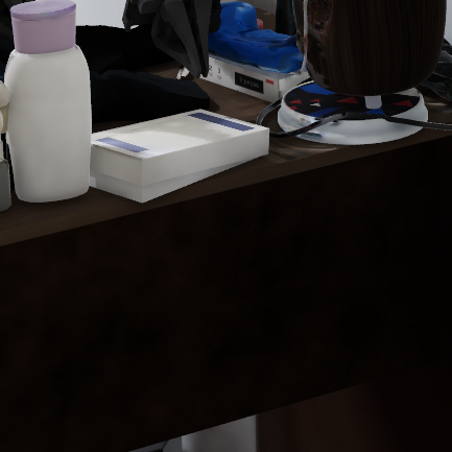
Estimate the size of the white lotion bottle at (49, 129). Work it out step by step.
Real size ≈ 19.2 cm
Endpoints: (42, 0), (54, 201)
Size in the image = √((54 - 42)² + (201 - 0)²) = 201 px
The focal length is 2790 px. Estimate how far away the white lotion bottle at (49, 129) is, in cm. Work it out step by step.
Distance from the camera = focal length · real size / size in the image = 2790 · 19.2 / 201 = 266.5 cm
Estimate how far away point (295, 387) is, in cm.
289.3
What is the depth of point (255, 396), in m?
2.869
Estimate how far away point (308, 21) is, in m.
2.742
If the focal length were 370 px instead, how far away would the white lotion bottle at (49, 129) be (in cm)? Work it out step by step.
Distance from the camera = focal length · real size / size in the image = 370 · 19.2 / 201 = 35.3 cm
